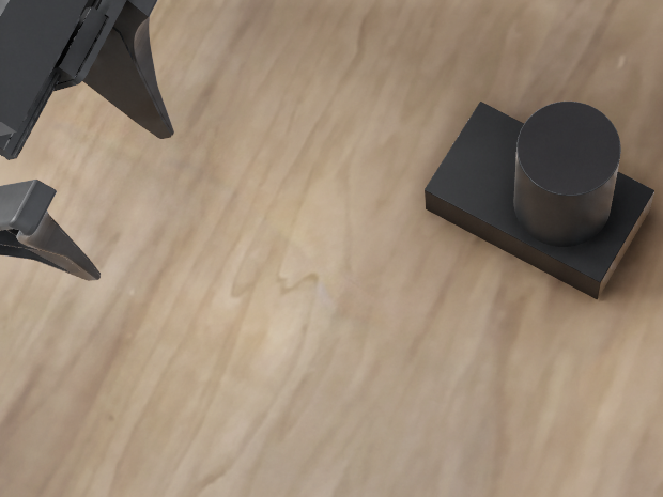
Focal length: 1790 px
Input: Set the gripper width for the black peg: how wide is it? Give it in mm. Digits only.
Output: 118
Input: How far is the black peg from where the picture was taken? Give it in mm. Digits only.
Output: 987
